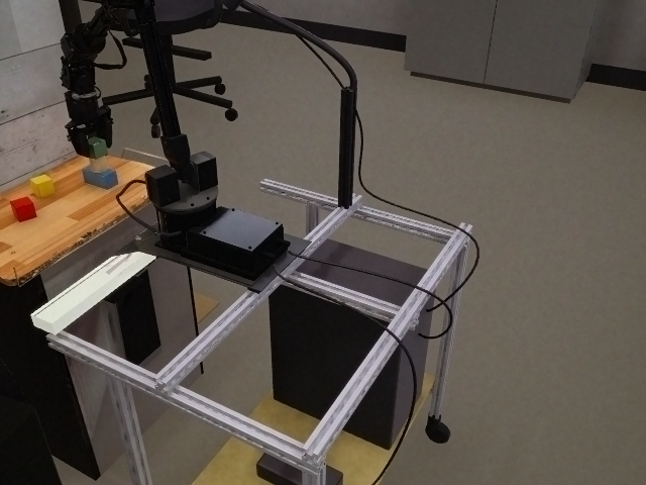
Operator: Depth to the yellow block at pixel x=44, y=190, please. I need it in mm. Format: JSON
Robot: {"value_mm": 1122}
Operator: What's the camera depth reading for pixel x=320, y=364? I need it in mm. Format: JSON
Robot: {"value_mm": 1082}
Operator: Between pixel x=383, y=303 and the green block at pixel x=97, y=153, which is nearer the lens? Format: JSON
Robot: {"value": "pixel x=383, y=303"}
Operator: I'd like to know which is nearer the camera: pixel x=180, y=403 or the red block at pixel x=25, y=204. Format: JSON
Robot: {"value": "pixel x=180, y=403"}
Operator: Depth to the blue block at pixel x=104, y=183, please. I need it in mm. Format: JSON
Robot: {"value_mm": 1148}
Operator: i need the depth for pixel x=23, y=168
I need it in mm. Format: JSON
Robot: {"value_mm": 1167}
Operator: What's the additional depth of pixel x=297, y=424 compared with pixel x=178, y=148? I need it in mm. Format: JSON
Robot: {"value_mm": 272}
